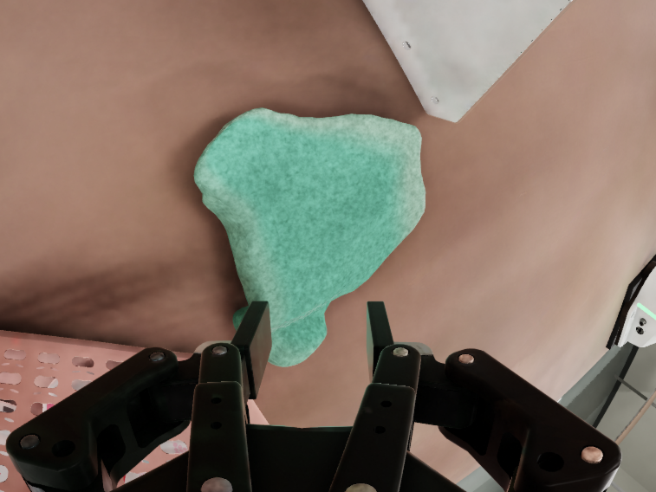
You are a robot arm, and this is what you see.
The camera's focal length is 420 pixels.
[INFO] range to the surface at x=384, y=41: 238 mm.
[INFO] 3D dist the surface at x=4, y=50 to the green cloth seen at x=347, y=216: 217 mm.
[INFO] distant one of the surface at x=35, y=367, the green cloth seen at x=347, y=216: The green cloth seen at x=347, y=216.
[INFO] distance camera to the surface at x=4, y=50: 144 mm.
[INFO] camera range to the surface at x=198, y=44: 191 mm.
